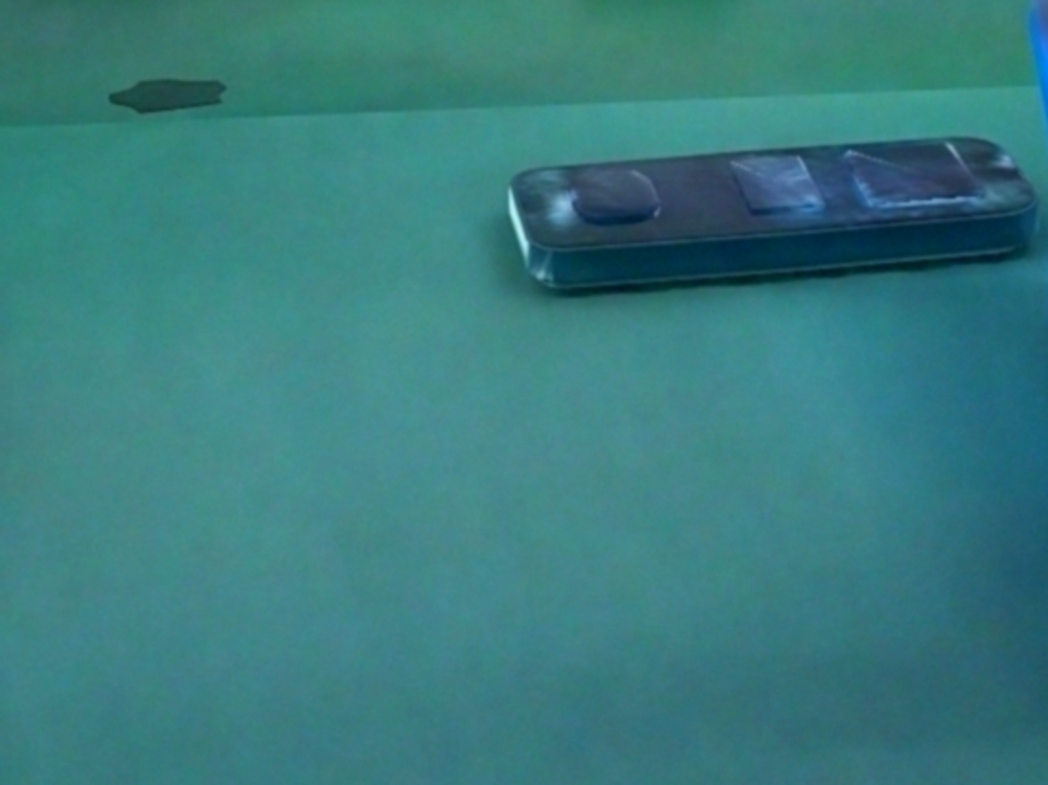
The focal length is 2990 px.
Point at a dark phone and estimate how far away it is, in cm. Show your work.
Location: (657, 221)
Endpoints: (515, 229), (1036, 191)
Apparent size = sqrt((1036 - 515)^2 + (229 - 191)^2) = 522 px
True size ≈ 11.7 cm
Distance = focal length * true size / apparent size = 2990 * 11.7 / 522 = 67.0 cm
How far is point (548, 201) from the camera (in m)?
0.665
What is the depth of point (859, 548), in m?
0.548
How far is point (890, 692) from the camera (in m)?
0.504
